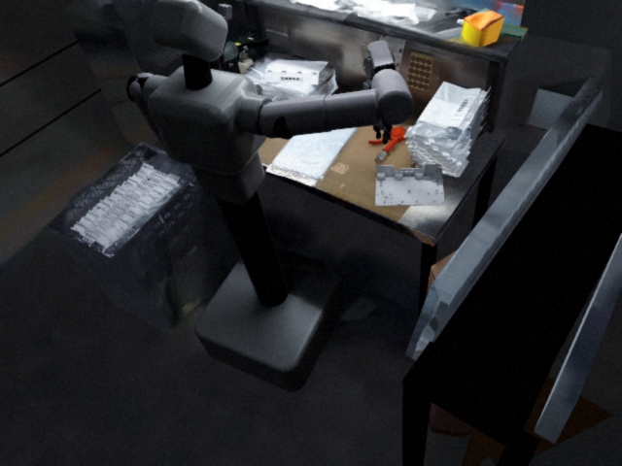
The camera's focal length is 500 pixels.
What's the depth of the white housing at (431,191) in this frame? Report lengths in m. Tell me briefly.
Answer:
1.6 m or so.
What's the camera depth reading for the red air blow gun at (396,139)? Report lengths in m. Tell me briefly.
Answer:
Somewhere near 1.8 m.
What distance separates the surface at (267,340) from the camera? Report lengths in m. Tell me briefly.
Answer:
1.9 m or so.
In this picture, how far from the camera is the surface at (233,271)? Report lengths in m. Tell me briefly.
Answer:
2.2 m.
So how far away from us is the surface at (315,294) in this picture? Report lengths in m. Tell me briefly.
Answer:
Close to 2.0 m.
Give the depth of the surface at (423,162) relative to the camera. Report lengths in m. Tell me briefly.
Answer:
Approximately 1.7 m.
